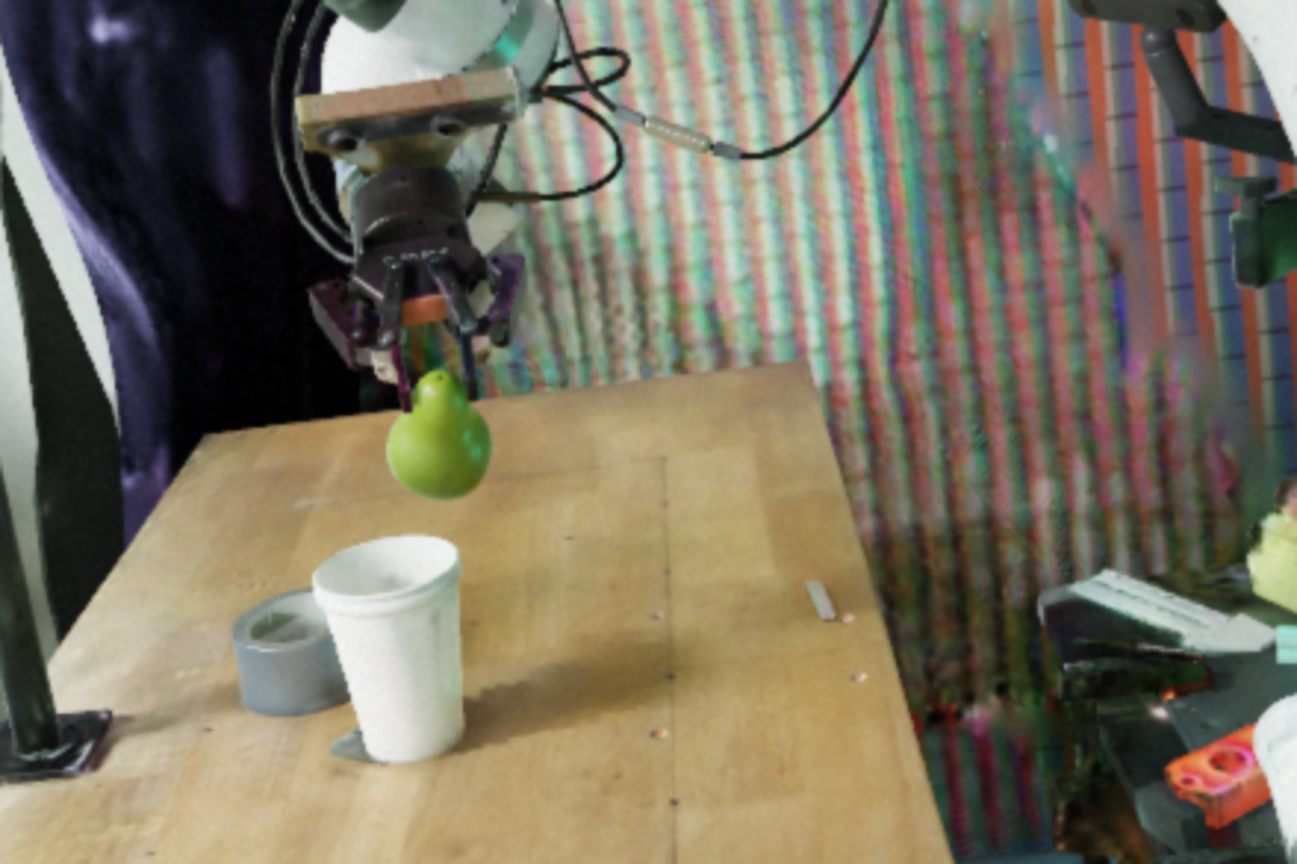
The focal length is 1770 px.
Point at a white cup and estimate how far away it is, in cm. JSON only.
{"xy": [399, 673], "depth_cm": 105.8}
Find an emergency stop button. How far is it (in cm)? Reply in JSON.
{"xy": [1295, 573], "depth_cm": 128.3}
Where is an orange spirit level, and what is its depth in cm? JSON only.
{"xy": [1215, 771], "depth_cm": 106.6}
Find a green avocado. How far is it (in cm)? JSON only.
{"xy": [428, 458], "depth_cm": 106.5}
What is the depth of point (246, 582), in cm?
138.4
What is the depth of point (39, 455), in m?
2.016
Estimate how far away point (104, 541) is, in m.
2.169
